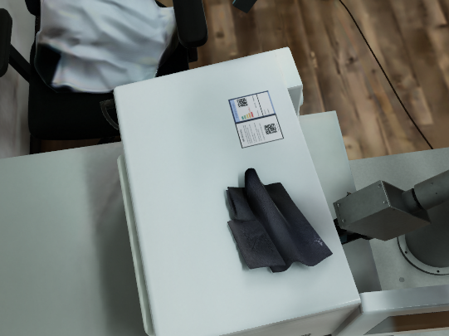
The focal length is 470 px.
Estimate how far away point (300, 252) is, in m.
0.613
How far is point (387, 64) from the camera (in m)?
1.958
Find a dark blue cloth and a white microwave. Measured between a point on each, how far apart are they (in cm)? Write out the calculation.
Dark blue cloth: at (263, 239), depth ~ 63.5 cm
White microwave: at (250, 109), depth ~ 73.3 cm
Gap in the image plane ~ 20.2 cm
Depth gap = 73.3 - 63.5 = 9.8 cm
Straight-line distance = sqrt(gap in the image plane**2 + depth gap**2) = sqrt(20.2**2 + 9.8**2) = 22.5 cm
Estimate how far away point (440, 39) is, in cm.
198.2
